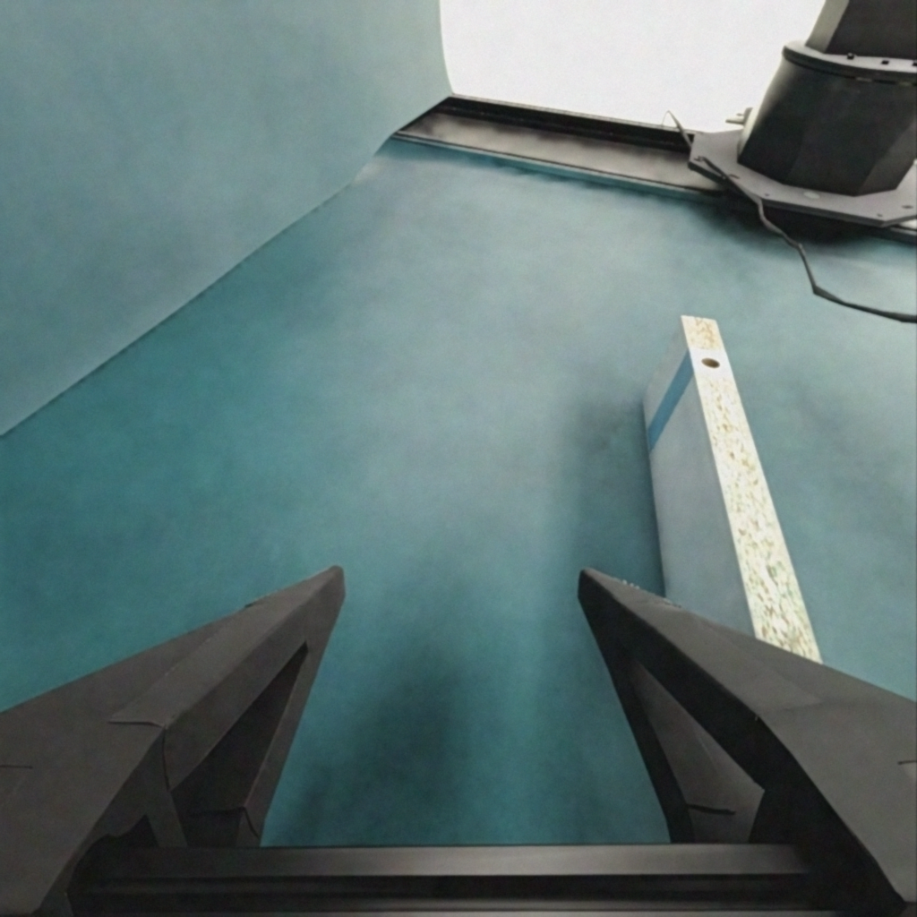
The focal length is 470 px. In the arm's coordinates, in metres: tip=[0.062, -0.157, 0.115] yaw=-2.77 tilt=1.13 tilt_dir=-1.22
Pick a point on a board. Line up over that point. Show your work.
Board: at (730, 492)
Going straight down, the gripper lands at: (456, 645)
Offset right in the image ≈ 0.089 m
Offset up in the image ≈ 0.032 m
Image right, in the arm's axes = (cos(yaw), sin(yaw)) = (cos(-2.77), sin(-2.77)) = (-0.932, -0.363)
Image up, in the arm's axes = (-sin(yaw), cos(yaw)) = (0.363, -0.932)
Move = offset right × image right + offset up × image up = 0.089 × (-0.932, -0.363) + 0.032 × (0.363, -0.932) = (-0.071, -0.062) m
Goal = tip + move = (0.062, -0.157) + (-0.071, -0.062) = (-0.009, -0.219) m
Length of the move = √((-0.071)² + (-0.062)²) = 0.094 m
Lined up before moving (within 0.02 m)? 0.094 ≥ 0.02, so no
